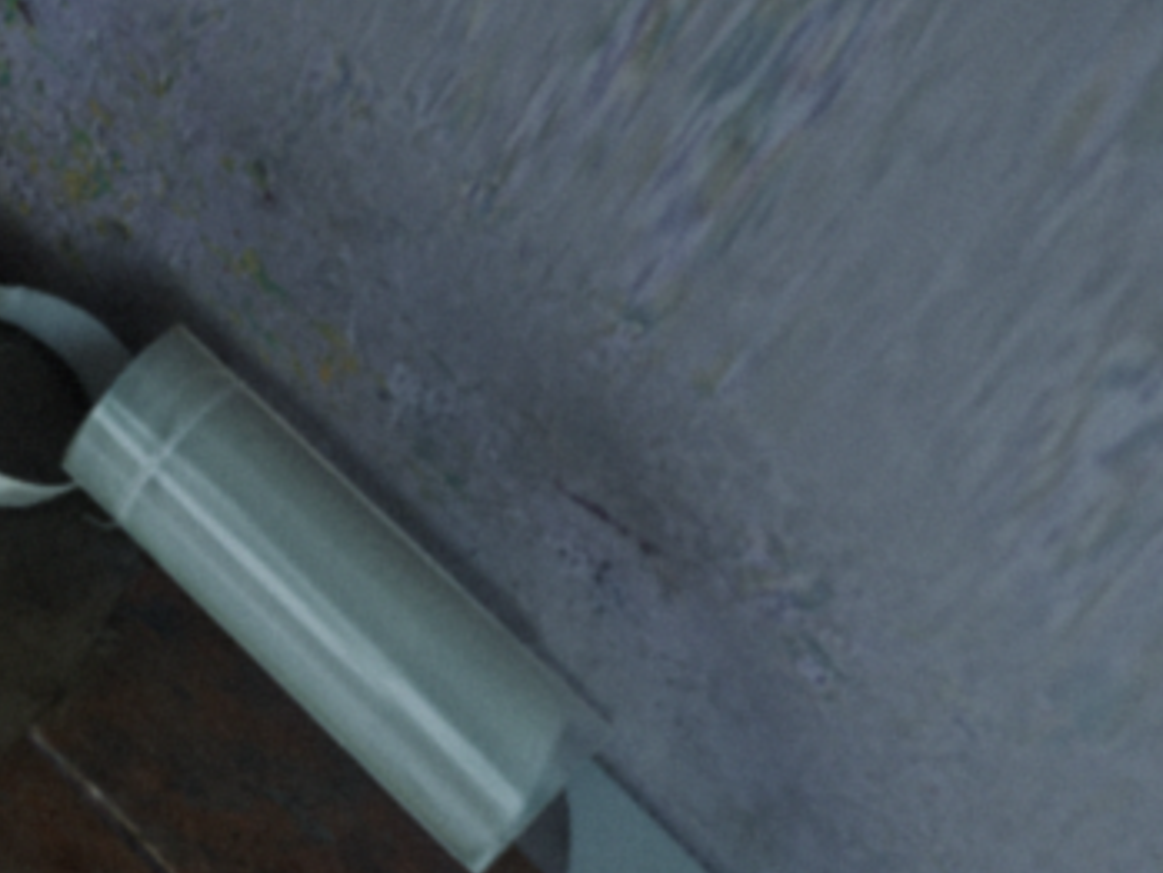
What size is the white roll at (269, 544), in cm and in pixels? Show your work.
Real size ~ 34.0 cm
Opposite edges: (106, 392), (546, 803)
Size in pixels = sqrt((546 - 106)**2 + (803 - 392)**2) = 602 px
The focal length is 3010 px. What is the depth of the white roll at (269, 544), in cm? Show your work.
Distance = focal length * real size / size in pixels = 3010 * 34.0 / 602 = 170.0 cm
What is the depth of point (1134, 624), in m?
1.462
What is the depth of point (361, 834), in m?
1.725
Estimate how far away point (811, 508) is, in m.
1.565
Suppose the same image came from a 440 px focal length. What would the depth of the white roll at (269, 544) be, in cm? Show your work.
Distance = focal length * real size / size in pixels = 440 * 34.0 / 602 = 24.9 cm
